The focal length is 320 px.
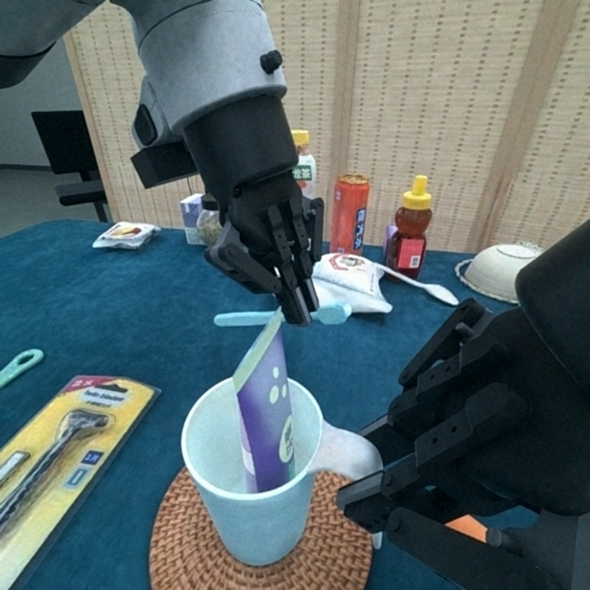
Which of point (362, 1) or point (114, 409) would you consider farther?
point (362, 1)

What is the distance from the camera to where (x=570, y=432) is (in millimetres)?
85

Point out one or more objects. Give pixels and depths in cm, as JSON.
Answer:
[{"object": "light blue toothbrush", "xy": [218, 321], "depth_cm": 37.5}, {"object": "yellow razor package", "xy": [64, 463], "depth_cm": 26.5}, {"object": "red drink can", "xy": [346, 233], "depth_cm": 54.3}, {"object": "white plastic spoon", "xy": [449, 296], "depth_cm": 48.1}, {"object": "purple toothpaste tube", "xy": [262, 410], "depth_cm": 14.6}, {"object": "honey bottle", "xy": [406, 256], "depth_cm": 50.5}]

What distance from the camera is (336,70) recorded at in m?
0.99

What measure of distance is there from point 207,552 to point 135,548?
0.174 feet

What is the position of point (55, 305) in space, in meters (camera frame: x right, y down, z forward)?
(-0.356, 0.015, 0.476)

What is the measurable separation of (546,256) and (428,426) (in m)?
0.10

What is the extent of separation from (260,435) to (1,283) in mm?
609

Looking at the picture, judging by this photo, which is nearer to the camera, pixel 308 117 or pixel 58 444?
pixel 58 444

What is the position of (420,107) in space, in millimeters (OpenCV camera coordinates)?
(376, -562, 958)

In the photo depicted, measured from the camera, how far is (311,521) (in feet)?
0.76

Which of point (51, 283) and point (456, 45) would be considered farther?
point (456, 45)

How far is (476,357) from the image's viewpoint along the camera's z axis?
0.401 ft

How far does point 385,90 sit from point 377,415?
1010mm

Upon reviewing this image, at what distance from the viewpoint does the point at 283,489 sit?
0.493ft

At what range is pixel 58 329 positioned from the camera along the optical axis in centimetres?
42.9

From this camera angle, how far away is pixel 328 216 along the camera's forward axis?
4.014 ft

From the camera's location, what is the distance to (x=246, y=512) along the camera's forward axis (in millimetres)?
155
